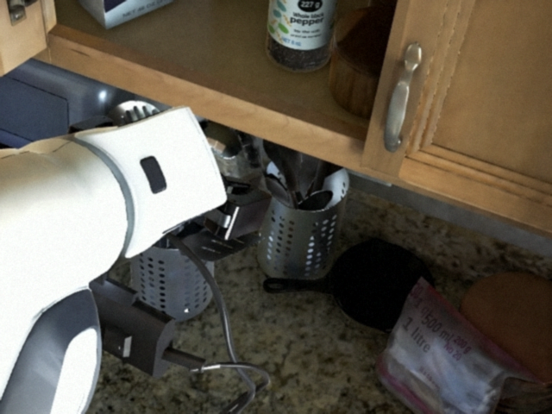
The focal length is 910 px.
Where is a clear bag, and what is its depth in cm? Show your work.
Pixel: (421, 367)
Endpoints: (395, 325), (494, 411)
Apparent span = √((494 − 395)² + (411 − 325)²) = 131 px
Real span ≈ 17.2 cm
Depth = focal length × real span / apparent span = 910 × 17.2 / 131 = 119.5 cm
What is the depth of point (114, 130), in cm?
52.9
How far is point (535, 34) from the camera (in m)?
0.683
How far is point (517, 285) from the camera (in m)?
1.304
